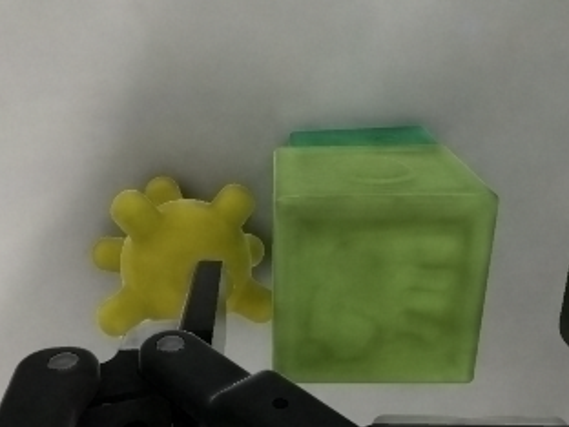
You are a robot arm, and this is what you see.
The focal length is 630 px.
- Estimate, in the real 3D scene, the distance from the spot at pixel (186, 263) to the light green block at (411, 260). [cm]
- ~8.8 cm
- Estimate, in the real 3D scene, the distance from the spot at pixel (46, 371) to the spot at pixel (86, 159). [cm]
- ~16.6 cm
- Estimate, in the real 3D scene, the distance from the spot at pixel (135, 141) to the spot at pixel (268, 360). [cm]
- ~11.8 cm
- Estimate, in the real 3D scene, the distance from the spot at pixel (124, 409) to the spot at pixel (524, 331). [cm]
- ~22.9 cm
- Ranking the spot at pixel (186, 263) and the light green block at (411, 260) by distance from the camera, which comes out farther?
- the spot at pixel (186, 263)
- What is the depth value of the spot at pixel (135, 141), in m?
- ~0.256 m
